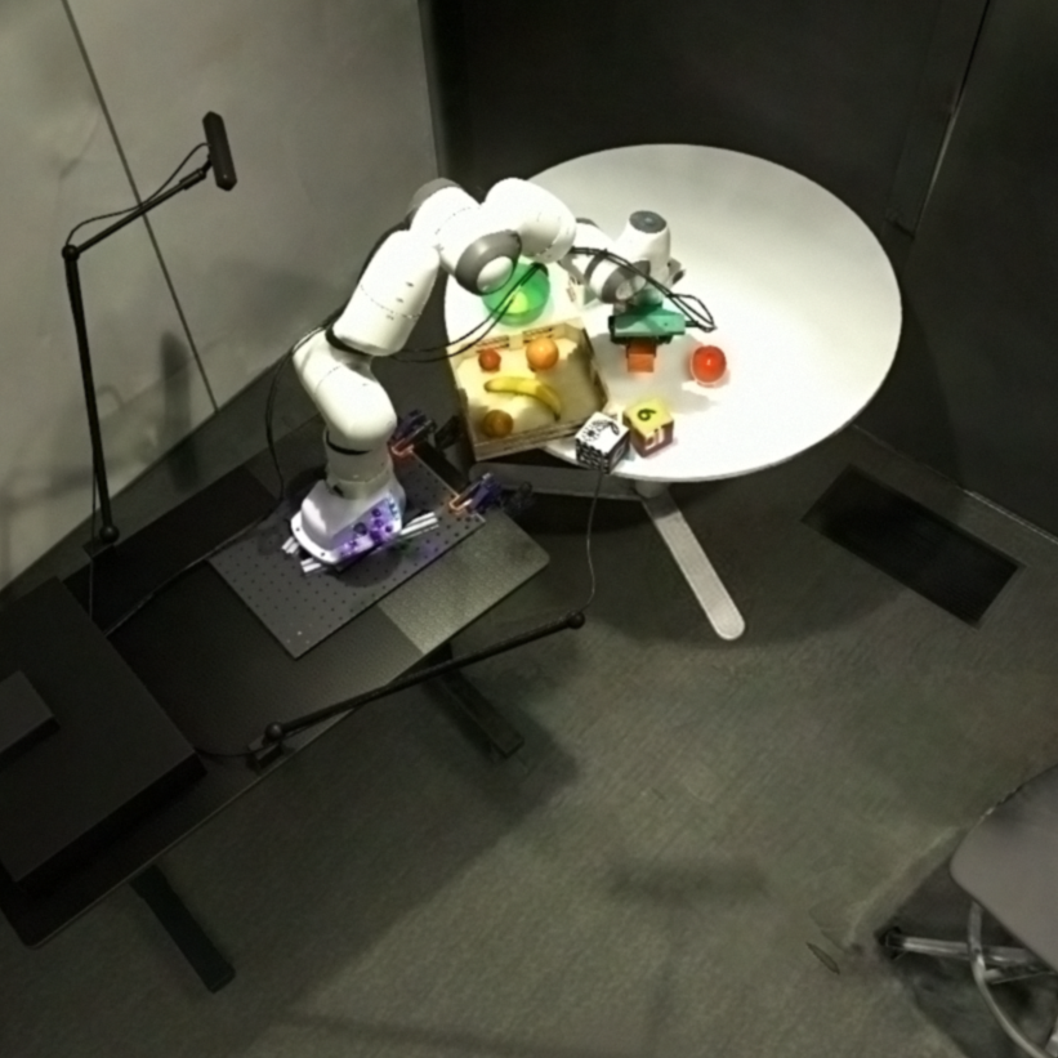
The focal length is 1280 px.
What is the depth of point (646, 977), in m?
2.783
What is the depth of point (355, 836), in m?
2.986
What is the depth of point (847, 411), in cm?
264.0
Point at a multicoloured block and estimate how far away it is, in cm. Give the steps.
Location: (647, 420)
Opposite edges: (638, 403), (661, 449)
Apparent size = √((661 - 638)² + (449 - 403)²) = 51 px
Physical size ≈ 10.4 cm
Depth = focal length · physical size / apparent size = 1280 · 10.4 / 51 = 261.0 cm
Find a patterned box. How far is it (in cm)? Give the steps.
Location: (605, 437)
Opposite edges: (593, 469), (618, 422)
Apparent size = √((618 - 593)² + (469 - 422)²) = 53 px
Physical size ≈ 10.7 cm
Depth = focal length · physical size / apparent size = 1280 · 10.7 / 53 = 258.4 cm
